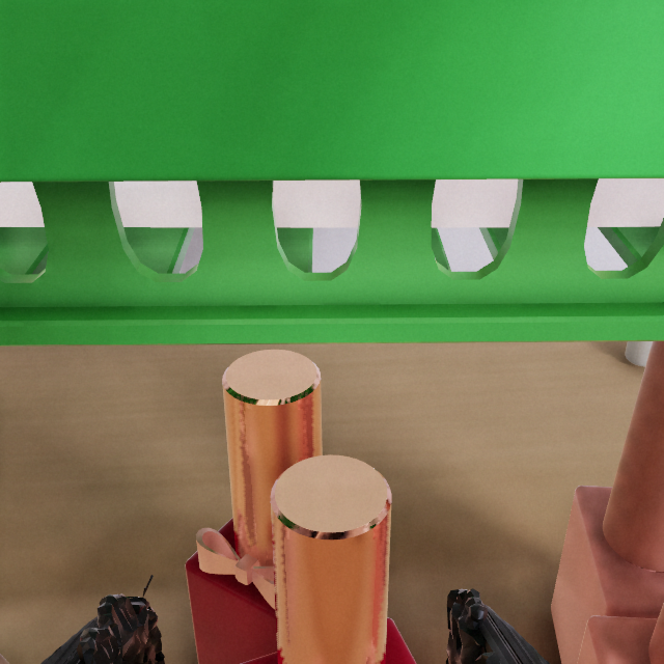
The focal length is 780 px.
Of the spot at x=155, y=550 and the spot at x=9, y=216, the camera is farther from the spot at x=155, y=550.
The spot at x=218, y=464 appears at a camera distance of 22.4 centimeters.
Measured from the camera, the closer of the spot at x=386, y=362 and the spot at x=76, y=244 is the spot at x=76, y=244.
Comparing the spot at x=49, y=658 with the spot at x=616, y=136, the object at greater depth is the spot at x=49, y=658.
